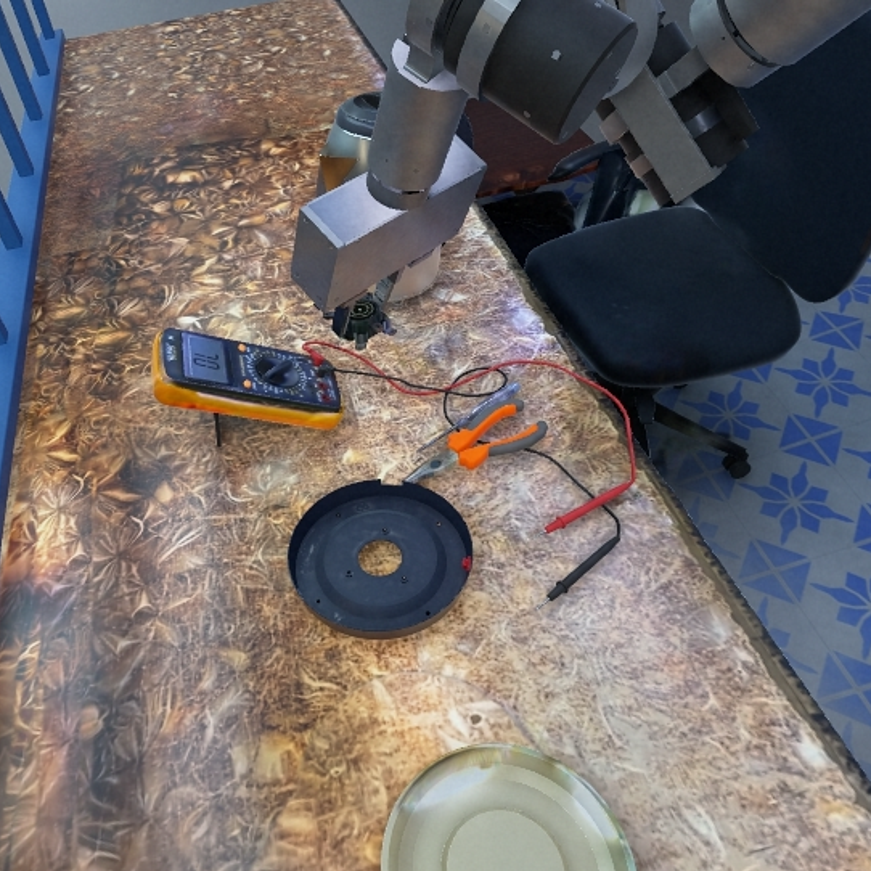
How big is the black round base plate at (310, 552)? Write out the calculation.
True span ≈ 15.6 cm
Edge pixels: (287, 559), (472, 559)
Span in the image = 472 - 287 = 185 px
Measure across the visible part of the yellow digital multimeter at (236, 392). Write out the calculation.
True span ≈ 18.3 cm
Edge pixels: (152, 381), (343, 407)
Span in the image = sqrt((343 - 152)^2 + (407 - 381)^2) = 193 px
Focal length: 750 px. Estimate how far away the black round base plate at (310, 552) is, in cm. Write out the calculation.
Depth = focal length * true span / span in the image = 750 * 15.6 / 185 = 63.2 cm
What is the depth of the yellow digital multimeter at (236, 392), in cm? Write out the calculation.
Depth = focal length * true span / span in the image = 750 * 18.3 / 193 = 71.1 cm
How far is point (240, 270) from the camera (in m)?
0.969
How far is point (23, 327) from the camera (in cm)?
90.5
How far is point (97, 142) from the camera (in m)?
1.282
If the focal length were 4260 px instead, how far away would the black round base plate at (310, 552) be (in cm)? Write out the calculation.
Depth = focal length * true span / span in the image = 4260 * 15.6 / 185 = 359.2 cm
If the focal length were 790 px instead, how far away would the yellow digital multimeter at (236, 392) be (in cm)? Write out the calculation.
Depth = focal length * true span / span in the image = 790 * 18.3 / 193 = 74.9 cm
